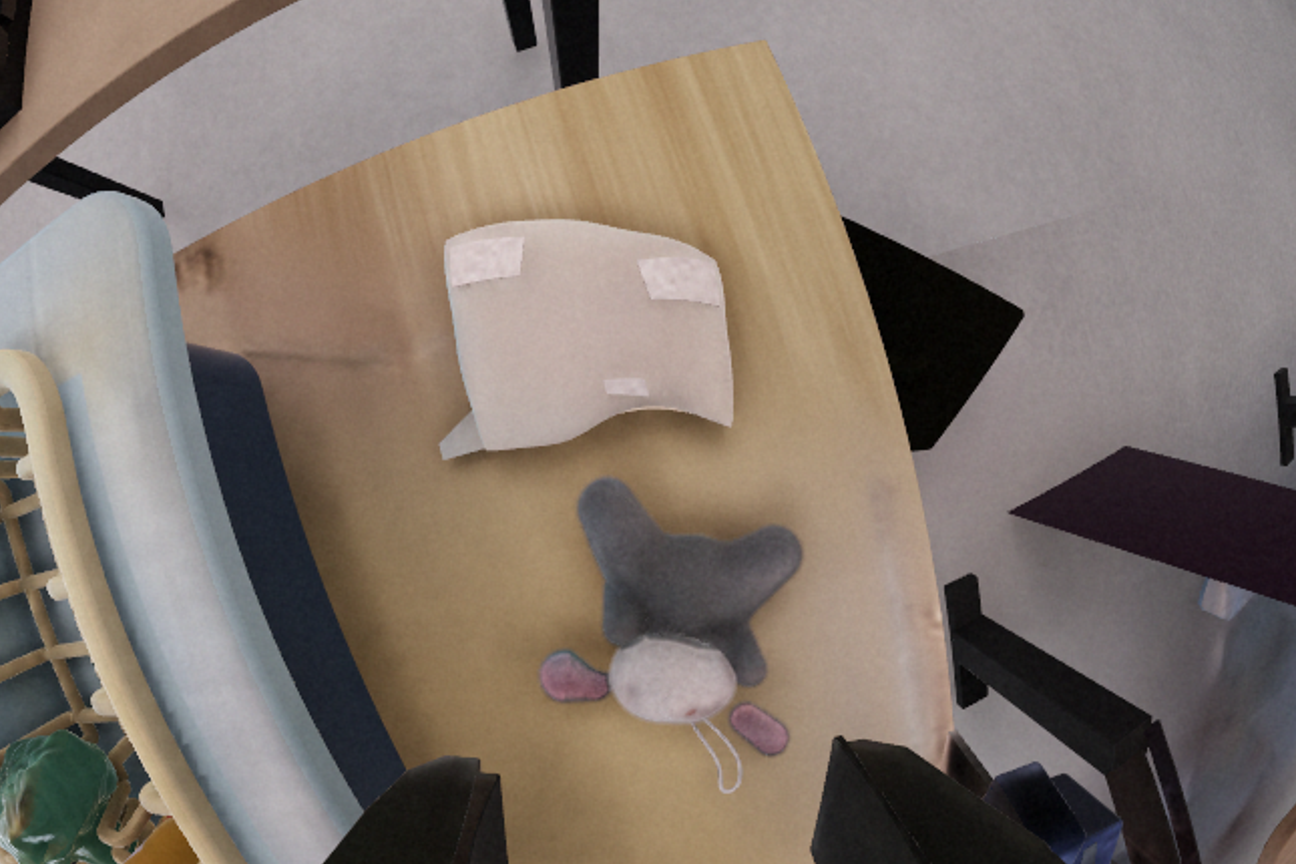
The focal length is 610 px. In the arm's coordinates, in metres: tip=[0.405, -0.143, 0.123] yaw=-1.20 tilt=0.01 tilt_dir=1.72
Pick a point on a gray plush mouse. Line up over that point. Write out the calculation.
Gray plush mouse: pixel (712, 585)
Spot straight below the gripper: (631, 636)
Gap right in the image ≈ 0.021 m
Gap up in the image ≈ 0.013 m
Image right, in the arm's axes = (cos(yaw), sin(yaw)) = (cos(-1.20), sin(-1.20)) = (0.362, -0.932)
Image up, in the arm's axes = (-sin(yaw), cos(yaw)) = (0.932, 0.362)
Move = gap right · image right + gap up · image up = 0.021 · (0.362, -0.932) + 0.013 · (0.932, 0.362) = (0.020, -0.015) m
New position = tip + move = (0.405, -0.143) + (0.020, -0.015) = (0.425, -0.158) m
Distance to move = √(0.020² + (-0.015)²) = 0.025 m
Lined up already (within 0.02 m)? 0.025 ≥ 0.02, so no
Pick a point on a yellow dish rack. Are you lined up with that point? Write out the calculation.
Yellow dish rack: pixel (91, 589)
Spot straight below the gripper: (631, 636)
Gap right in the image ≈ -0.103 m
Gap up in the image ≈ 0.028 m
Image right, in the arm's axes = (cos(yaw), sin(yaw)) = (cos(-1.20), sin(-1.20)) = (0.362, -0.932)
Image up, in the arm's axes = (-sin(yaw), cos(yaw)) = (0.932, 0.362)
Move = gap right · image right + gap up · image up = -0.103 · (0.362, -0.932) + 0.028 · (0.932, 0.362) = (-0.011, 0.106) m
New position = tip + move = (0.405, -0.143) + (-0.011, 0.106) = (0.394, -0.037) m
Distance to move = √((-0.011)² + 0.106²) = 0.107 m
Lined up (within 0.02 m)? 0.107 ≥ 0.02, so no
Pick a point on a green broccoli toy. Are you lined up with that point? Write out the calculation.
Green broccoli toy: pixel (77, 778)
Spot straight below the gripper: (631, 636)
Gap right in the image ≈ -0.153 m
Gap up in the image ≈ -0.043 m
Image right, in the arm's axes = (cos(yaw), sin(yaw)) = (cos(-1.20), sin(-1.20)) = (0.362, -0.932)
Image up, in the arm's axes = (-sin(yaw), cos(yaw)) = (0.932, 0.362)
Move = gap right · image right + gap up · image up = -0.153 · (0.362, -0.932) + (-0.043) · (0.932, 0.362) = (-0.095, 0.127) m
New position = tip + move = (0.405, -0.143) + (-0.095, 0.127) = (0.310, -0.016) m
Distance to move = √((-0.095)² + 0.127²) = 0.159 m
Lined up (within 0.02 m)? 0.159 ≥ 0.02, so no
